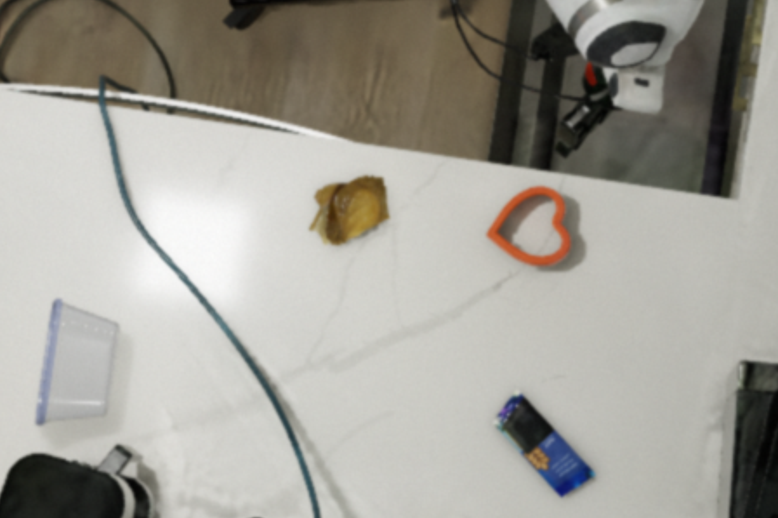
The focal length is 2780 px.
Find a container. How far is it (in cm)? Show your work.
Position in the image: (75, 345)
Endpoints: (76, 418), (91, 313)
Span in the image = sqrt((91 - 76)^2 + (418 - 313)^2) = 106 px
Real span: about 12.9 cm
Depth = focal length * real span / span in the image = 2780 * 12.9 / 106 = 338.3 cm
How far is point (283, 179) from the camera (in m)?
3.529
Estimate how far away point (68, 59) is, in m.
4.481
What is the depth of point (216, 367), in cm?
348.5
